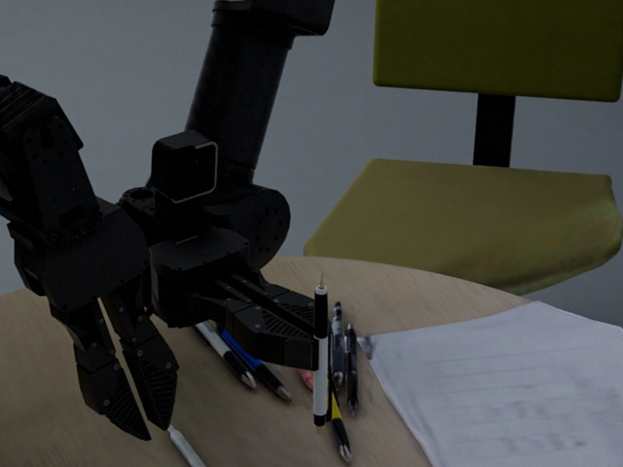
**Work out how far the white pen barrel at x=320, y=387 is from the camera's viewpoint.**
1.17 m

**Calculate the distance from the black pen at x=354, y=401 to the white pen barrel at x=320, y=387.**
0.15 m

**Give me the depth of the spot at x=212, y=261.**
1.23 m

**Work out how far the spot at x=432, y=178 is from the camera's viewpoint.**
2.40 m

**Depth estimate for the black pen at x=354, y=401, please.**
1.32 m

**What depth would a depth sensor at the camera report for the spot at x=532, y=272?**
2.14 m

